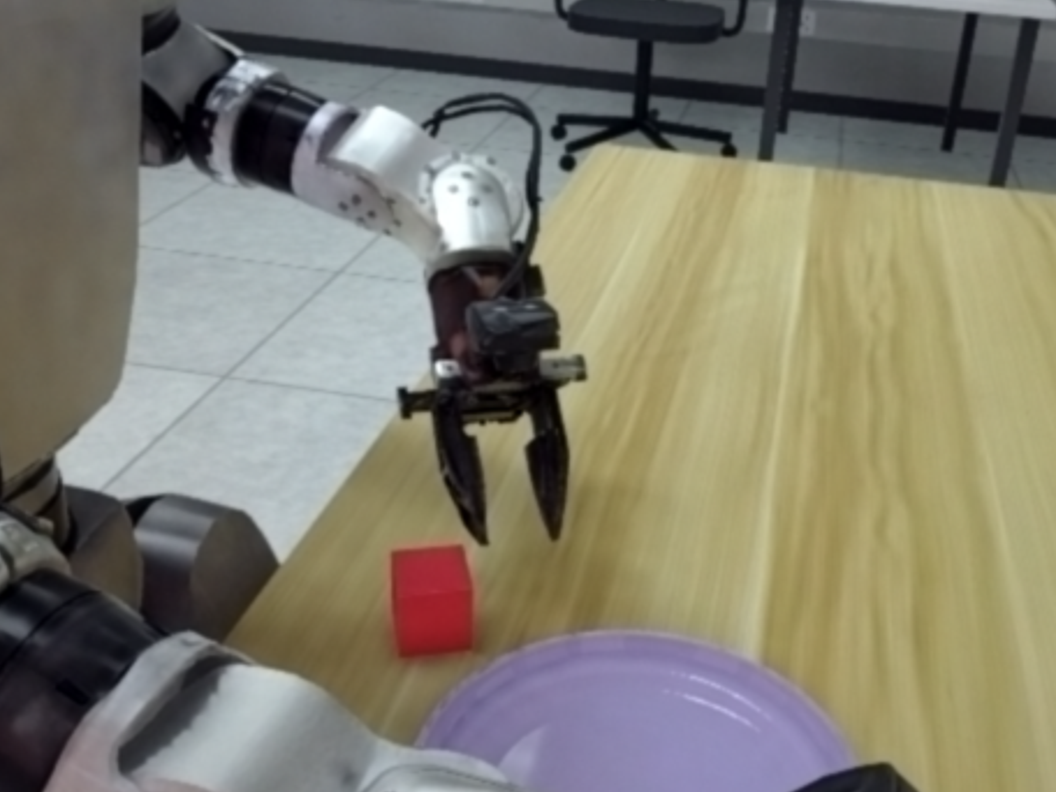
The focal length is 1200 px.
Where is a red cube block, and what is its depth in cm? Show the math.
Pixel: (445, 577)
Edges: (428, 546), (437, 652)
Size in pixels = sqrt((437 - 428)**2 + (652 - 546)**2) = 106 px
Real size ~ 5.4 cm
Depth = focal length * real size / size in pixels = 1200 * 5.4 / 106 = 61.1 cm
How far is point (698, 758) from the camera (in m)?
0.551
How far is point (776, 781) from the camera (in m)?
0.541
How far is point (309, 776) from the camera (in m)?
0.291
